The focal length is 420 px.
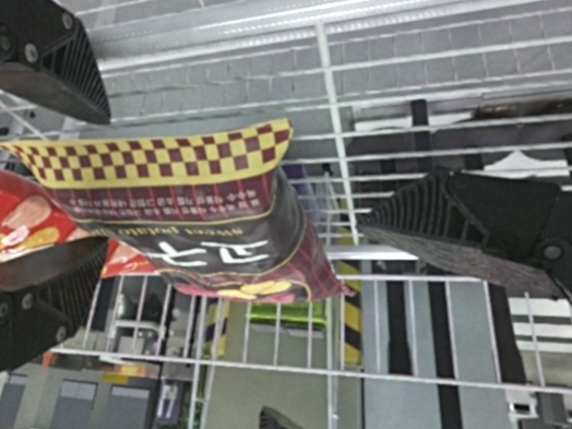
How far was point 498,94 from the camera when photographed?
1415mm

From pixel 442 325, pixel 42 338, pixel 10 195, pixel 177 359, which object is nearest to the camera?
pixel 42 338

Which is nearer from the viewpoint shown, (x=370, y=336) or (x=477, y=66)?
(x=477, y=66)

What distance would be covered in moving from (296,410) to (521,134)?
53.66 inches

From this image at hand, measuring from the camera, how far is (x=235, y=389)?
6.053ft

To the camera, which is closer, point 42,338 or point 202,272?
point 42,338

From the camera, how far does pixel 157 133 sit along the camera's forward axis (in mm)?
1703

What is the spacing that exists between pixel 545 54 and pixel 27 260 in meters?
1.46

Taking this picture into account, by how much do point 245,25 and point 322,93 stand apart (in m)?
1.34

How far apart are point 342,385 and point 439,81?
1.22 metres

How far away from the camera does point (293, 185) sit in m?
1.62

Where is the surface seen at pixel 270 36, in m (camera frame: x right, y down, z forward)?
(-0.020, -0.208, 0.487)

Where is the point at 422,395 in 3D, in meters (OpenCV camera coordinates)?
(0.579, 0.775, 1.882)

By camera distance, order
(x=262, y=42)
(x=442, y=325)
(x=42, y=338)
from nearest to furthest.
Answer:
(x=42, y=338), (x=262, y=42), (x=442, y=325)

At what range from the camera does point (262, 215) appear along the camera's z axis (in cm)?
17.1

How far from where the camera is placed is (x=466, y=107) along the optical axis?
147.9 centimetres

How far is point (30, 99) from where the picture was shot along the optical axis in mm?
153

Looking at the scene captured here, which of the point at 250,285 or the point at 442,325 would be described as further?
the point at 442,325

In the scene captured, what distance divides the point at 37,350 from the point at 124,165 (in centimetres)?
7.6

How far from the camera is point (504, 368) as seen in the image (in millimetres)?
1338

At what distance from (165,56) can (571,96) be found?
4.567ft

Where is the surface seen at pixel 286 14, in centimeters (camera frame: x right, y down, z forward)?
(0.0, -6.9, 14.4)

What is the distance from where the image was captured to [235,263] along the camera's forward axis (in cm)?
21.7
